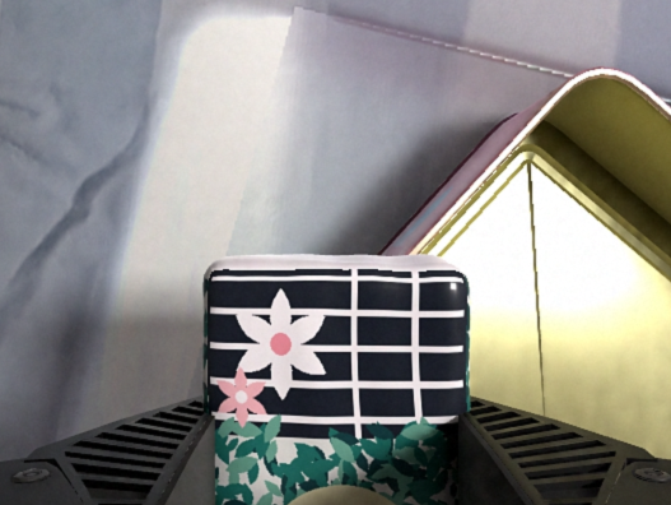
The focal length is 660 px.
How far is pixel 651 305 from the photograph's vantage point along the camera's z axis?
0.258 meters

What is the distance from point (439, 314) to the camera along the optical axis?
5.02 inches

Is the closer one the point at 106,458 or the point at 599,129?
the point at 106,458

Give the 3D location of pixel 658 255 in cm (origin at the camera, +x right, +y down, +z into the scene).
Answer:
(12.5, 0.1, 25.9)

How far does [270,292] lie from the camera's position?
12.6cm

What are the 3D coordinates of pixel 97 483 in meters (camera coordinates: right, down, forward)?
(-0.034, 0.033, 0.094)

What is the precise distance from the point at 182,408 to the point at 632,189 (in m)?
0.197

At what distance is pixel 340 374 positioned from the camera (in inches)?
5.03

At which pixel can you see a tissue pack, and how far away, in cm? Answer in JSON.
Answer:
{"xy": [373, 355], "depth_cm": 12.8}

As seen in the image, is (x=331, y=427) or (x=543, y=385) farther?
(x=543, y=385)

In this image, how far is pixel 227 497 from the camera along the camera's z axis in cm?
12.7

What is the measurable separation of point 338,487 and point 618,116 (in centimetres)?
15.2

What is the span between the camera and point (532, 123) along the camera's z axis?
7.32 inches

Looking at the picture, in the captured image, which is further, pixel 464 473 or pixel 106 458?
pixel 464 473

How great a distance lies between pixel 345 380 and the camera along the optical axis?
0.128 meters

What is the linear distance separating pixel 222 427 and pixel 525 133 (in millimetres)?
117

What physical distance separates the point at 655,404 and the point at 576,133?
0.354 feet

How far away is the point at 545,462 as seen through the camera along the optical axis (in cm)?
10.4
